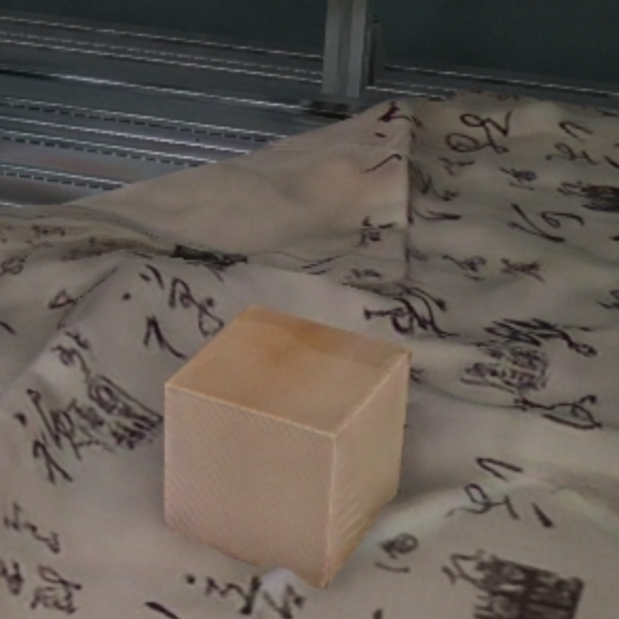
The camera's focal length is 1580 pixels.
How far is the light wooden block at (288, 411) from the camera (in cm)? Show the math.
Actual size: about 8.2 cm
Opposite edges: (247, 561), (313, 321)
Size in pixels = sqrt((313 - 247)^2 + (561 - 321)^2) = 249 px
Depth = focal length * actual size / size in pixels = 1580 * 8.2 / 249 = 52.0 cm
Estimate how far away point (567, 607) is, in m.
0.493
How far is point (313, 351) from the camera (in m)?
0.510
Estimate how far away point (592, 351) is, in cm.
62.3
